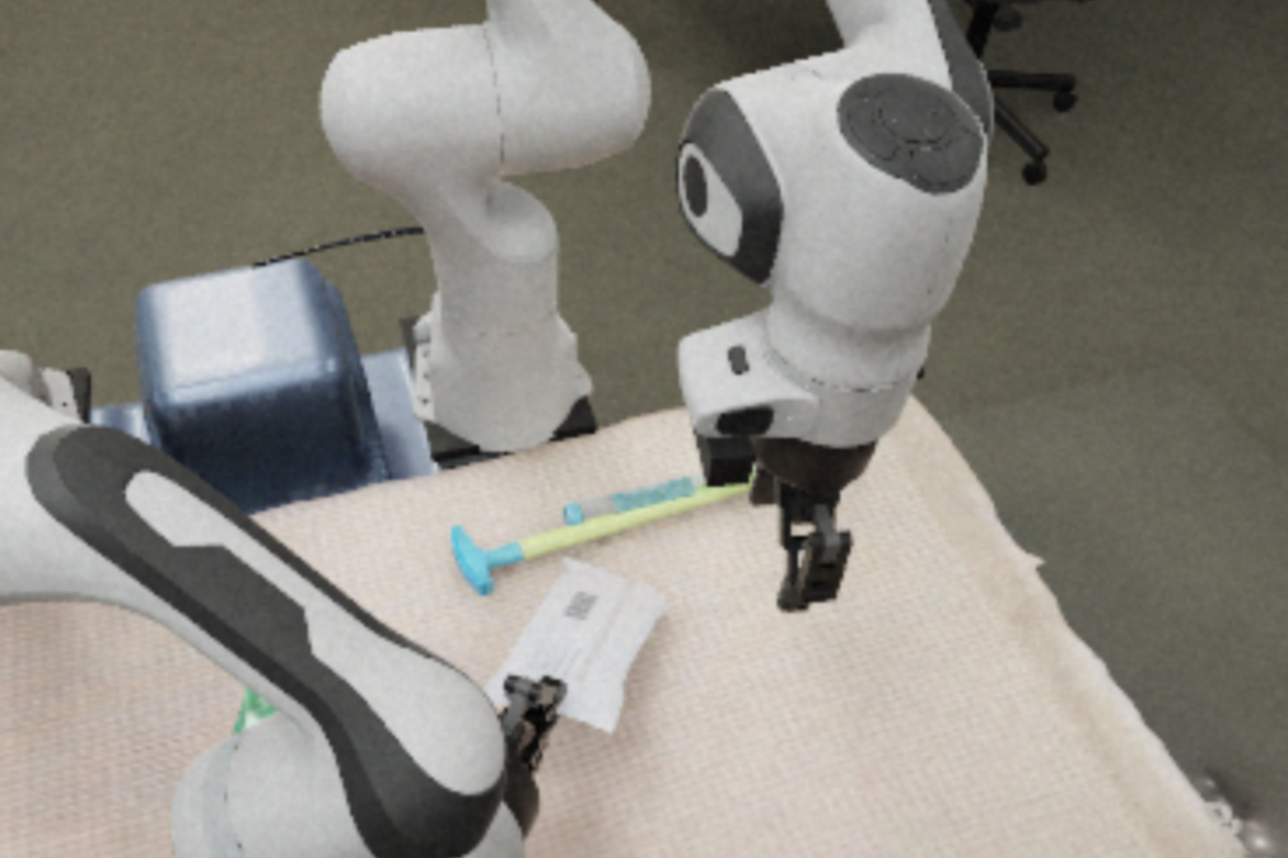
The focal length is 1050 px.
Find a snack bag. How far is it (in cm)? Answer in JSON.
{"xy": [607, 628], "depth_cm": 85.0}
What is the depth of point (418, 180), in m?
0.806
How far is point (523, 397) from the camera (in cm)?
101.2
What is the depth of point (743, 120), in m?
0.534
